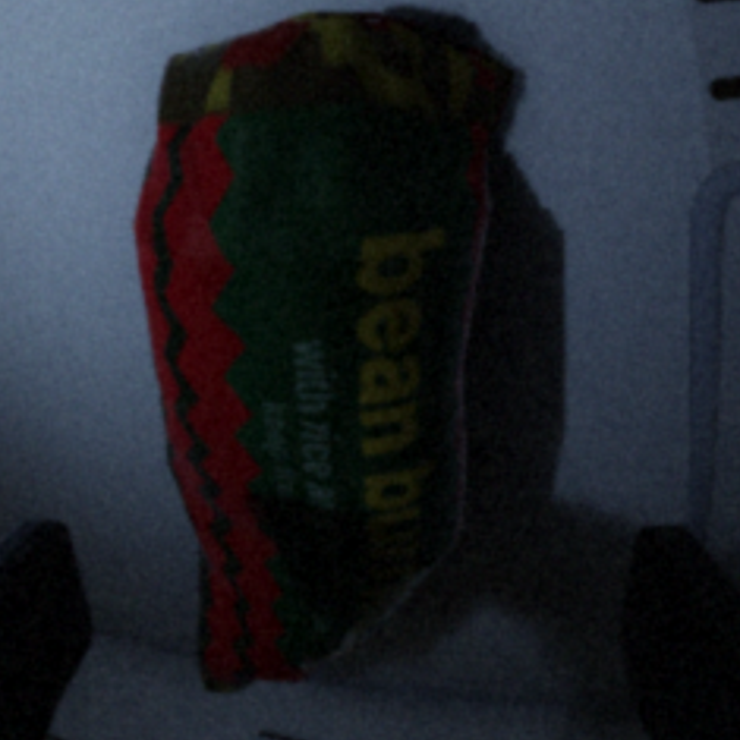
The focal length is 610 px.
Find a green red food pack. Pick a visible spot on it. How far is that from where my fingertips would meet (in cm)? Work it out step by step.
Where the fingertips would meet: pixel (353, 552), depth: about 8.5 cm
Green red food pack: pixel (376, 155), depth: about 8.2 cm
Ahead = object depth - fingertip depth = 8.2 - 8.5 = -0.3 cm
Right of the fingertips: about 0.3 cm
Down from the fingertips: about -5.6 cm
Distance = sqrt(ahead^2 + right^2 + down^2) = sqrt((-0.3)^2 + 0.3^2 + (-5.6)^2) = 5.6 cm
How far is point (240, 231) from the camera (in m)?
0.073
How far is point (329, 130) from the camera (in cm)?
7.9
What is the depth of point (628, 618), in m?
0.075
